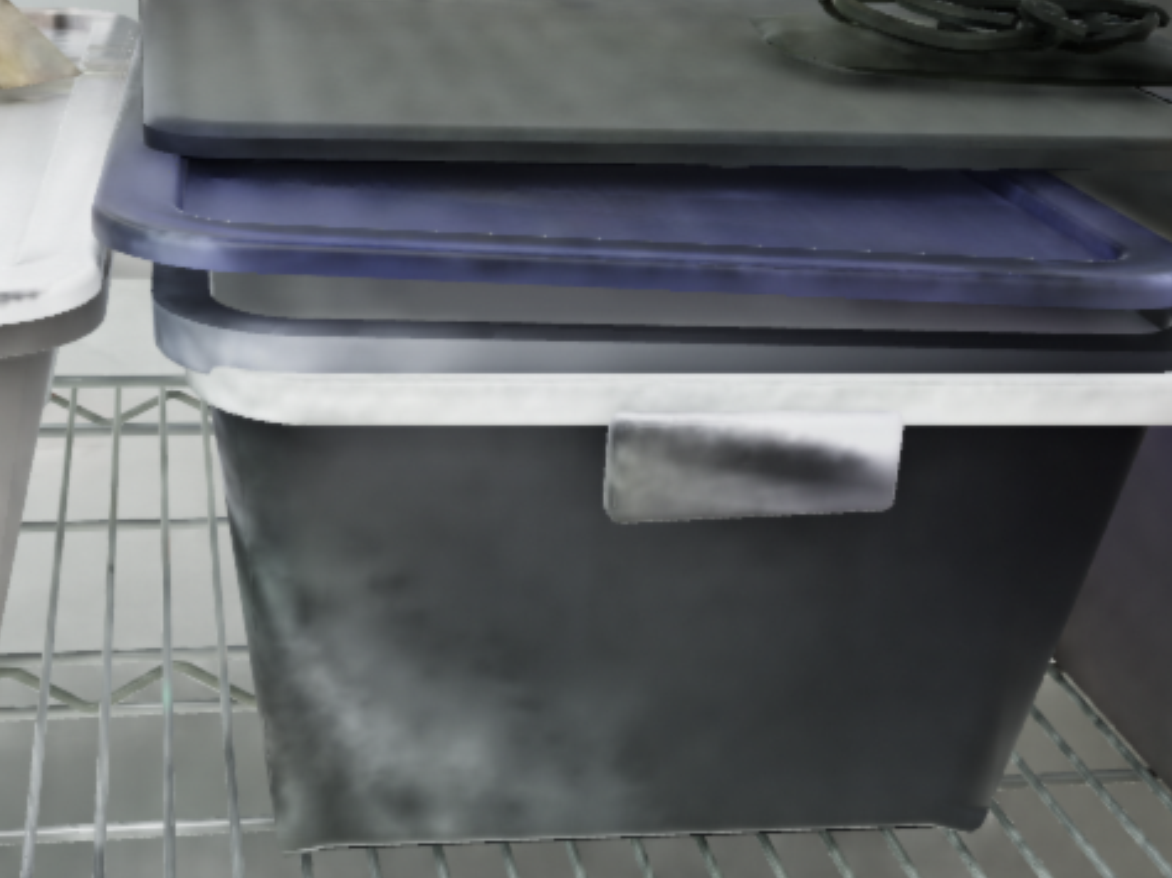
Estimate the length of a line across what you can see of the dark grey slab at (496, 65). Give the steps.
Actual span: about 34.5 cm
Endpoints: (141, 53), (1139, 87)
Span in pixels = sqrt((1139 - 141)^2 + (87 - 53)^2) = 999 px
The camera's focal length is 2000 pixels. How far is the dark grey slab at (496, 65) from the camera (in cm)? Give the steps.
Distance = focal length * actual span / span in pixels = 2000 * 34.5 / 999 = 69.1 cm
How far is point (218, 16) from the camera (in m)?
0.728
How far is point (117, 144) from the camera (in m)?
0.567
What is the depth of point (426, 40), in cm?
70.7
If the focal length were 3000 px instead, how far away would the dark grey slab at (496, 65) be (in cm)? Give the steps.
Distance = focal length * actual span / span in pixels = 3000 * 34.5 / 999 = 103.6 cm
